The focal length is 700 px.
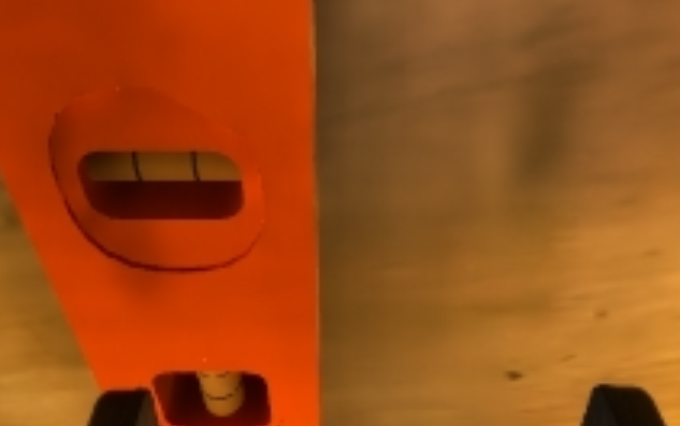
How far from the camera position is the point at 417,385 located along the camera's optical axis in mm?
168

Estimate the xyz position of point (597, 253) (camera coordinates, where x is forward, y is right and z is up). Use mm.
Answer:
(133, 48, -7)

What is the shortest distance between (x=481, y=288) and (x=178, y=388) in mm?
67

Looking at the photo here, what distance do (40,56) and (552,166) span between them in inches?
3.11

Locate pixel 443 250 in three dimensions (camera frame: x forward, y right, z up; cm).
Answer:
(13.1, 1.9, -0.7)

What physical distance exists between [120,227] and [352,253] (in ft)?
0.15

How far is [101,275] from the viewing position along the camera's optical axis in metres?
0.11

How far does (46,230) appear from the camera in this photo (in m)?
0.10

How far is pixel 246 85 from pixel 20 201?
3.8 centimetres

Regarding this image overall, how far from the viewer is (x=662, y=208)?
0.406ft

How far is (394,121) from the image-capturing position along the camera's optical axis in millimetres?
109

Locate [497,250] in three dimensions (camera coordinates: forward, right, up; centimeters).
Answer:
(13.2, 2.9, -0.7)

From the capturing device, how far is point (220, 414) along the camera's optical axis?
0.15 m

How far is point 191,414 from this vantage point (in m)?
0.15

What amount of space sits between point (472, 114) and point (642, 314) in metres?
0.07

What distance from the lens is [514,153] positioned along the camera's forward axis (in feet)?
0.37

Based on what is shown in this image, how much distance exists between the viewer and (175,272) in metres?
0.11
